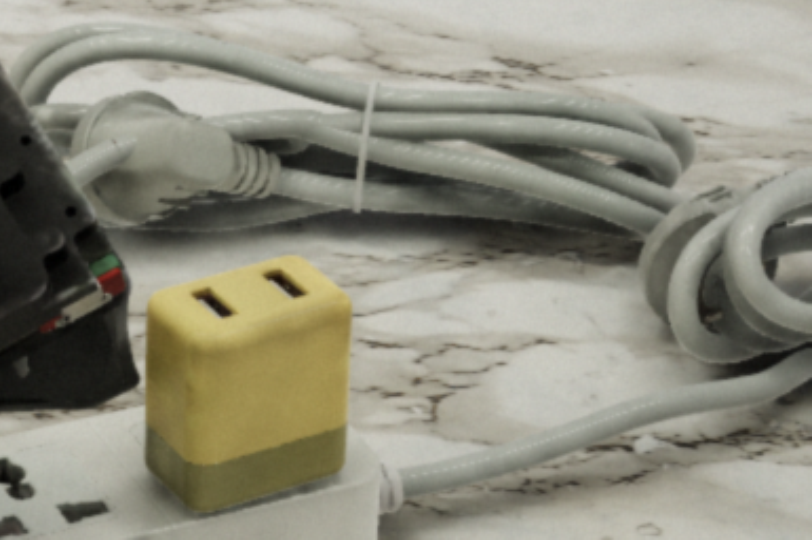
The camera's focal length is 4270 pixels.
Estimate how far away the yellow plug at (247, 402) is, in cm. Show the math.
Actual size ≈ 5.2 cm
Endpoints: (246, 501), (249, 266)
Apparent size = √((249 − 246)² + (501 − 266)²) = 235 px
Depth = focal length × actual size / apparent size = 4270 × 5.2 / 235 = 94.5 cm
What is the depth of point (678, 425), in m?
1.037
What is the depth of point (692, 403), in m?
1.017
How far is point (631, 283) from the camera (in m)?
1.097
